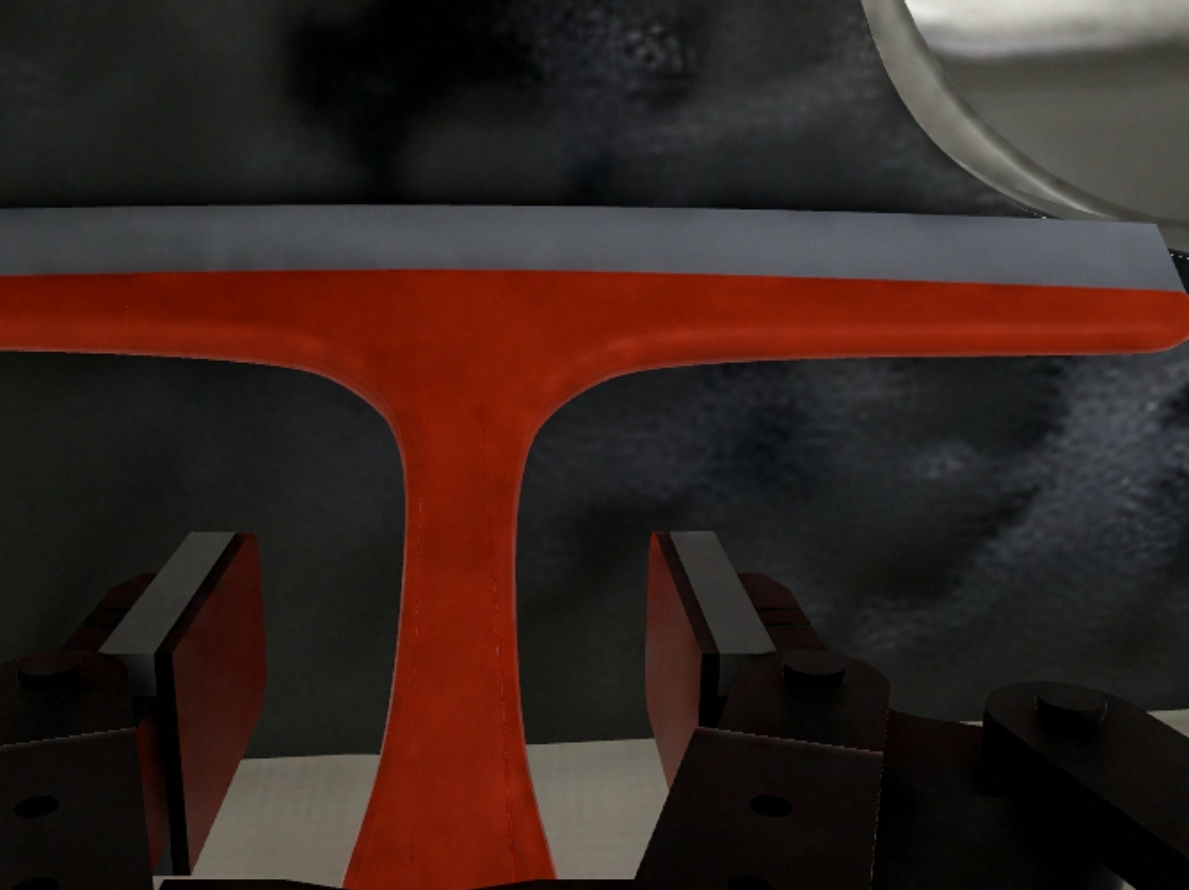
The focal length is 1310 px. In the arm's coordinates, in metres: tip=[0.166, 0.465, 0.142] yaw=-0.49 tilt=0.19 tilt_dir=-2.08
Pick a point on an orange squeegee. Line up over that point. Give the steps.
Orange squeegee: at (359, 283)
Where the gripper would land: (466, 432)
Error right in the picture ≈ -0.018 m
Error up in the picture ≈ 0.013 m
Picture right, in the arm's axes = (cos(yaw), sin(yaw)) = (cos(-0.49), sin(-0.49)) = (0.882, -0.471)
Picture up, in the arm's axes = (-sin(yaw), cos(yaw)) = (0.471, 0.882)
Move = error right · picture right + error up · picture up = -0.018 · (0.882, -0.471) + 0.013 · (0.471, 0.882) = (-0.010, 0.020) m
New position = tip + move = (0.166, 0.465) + (-0.010, 0.020) = (0.156, 0.485) m
Length of the move = √((-0.010)² + 0.020²) = 0.022 m
Lined up already (within 0.02 m)? 0.022 ≥ 0.02, so no
